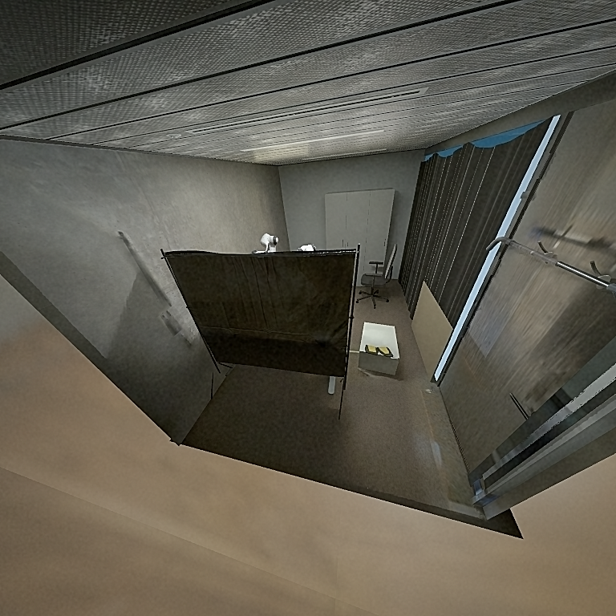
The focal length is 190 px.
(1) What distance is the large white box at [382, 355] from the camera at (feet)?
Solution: roughly 7.7 feet
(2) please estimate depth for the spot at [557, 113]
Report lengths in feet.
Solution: roughly 3.4 feet
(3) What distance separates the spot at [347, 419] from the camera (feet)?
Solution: roughly 6.7 feet
